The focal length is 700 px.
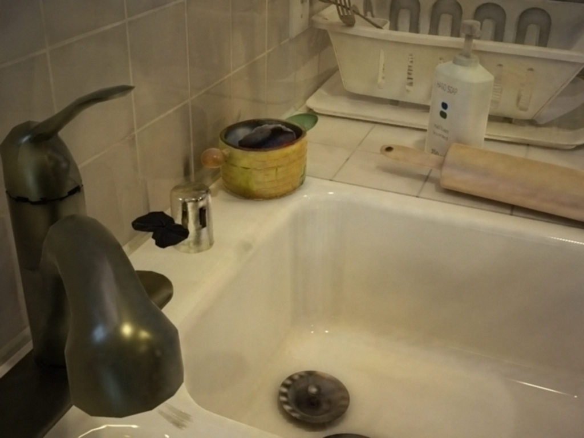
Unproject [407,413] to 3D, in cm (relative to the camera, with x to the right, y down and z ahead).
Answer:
(13.3, 22.4, 81.0)

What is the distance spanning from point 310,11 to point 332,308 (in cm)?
47.4

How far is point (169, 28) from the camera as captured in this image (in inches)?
28.16

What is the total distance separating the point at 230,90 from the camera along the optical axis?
2.888 feet

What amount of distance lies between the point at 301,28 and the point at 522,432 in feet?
2.087

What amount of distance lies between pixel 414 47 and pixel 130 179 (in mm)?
530

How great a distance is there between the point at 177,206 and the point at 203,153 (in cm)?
11.8

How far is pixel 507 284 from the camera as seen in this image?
32.24 inches

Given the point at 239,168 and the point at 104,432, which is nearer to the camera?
the point at 104,432

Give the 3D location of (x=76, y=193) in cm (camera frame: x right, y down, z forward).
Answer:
(-15.0, -1.8, 48.7)

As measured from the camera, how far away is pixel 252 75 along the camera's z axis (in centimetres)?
93.6

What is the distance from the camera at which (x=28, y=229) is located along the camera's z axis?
1.583 feet

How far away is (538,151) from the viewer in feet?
3.249

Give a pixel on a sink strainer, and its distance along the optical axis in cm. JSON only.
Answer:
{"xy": [316, 394], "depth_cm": 79.7}

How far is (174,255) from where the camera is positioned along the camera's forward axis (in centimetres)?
71.3

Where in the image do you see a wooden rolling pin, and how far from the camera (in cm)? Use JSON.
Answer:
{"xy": [481, 167], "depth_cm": 82.7}

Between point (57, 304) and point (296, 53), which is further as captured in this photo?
point (296, 53)

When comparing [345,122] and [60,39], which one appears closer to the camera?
[60,39]

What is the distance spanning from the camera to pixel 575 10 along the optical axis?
1224 mm
